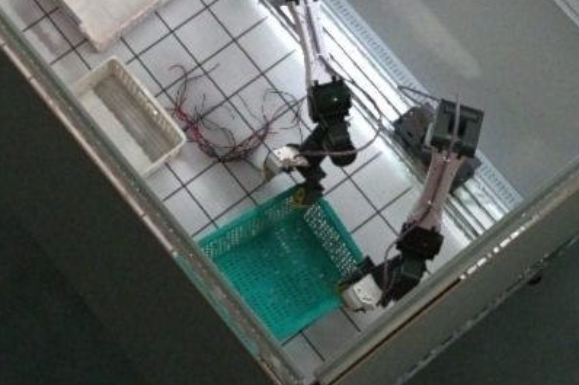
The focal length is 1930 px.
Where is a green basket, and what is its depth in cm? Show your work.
Pixel: (293, 320)
Opposite edges: (253, 208), (324, 315)
Span in pixels = sqrt((324 - 253)^2 + (315 - 208)^2) = 128 px
Physical span: about 26.6 cm
Depth = focal length * physical span / span in pixels = 1930 * 26.6 / 128 = 401.1 cm
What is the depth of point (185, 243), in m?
3.179
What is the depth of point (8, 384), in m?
4.777
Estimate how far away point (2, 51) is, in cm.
330.2
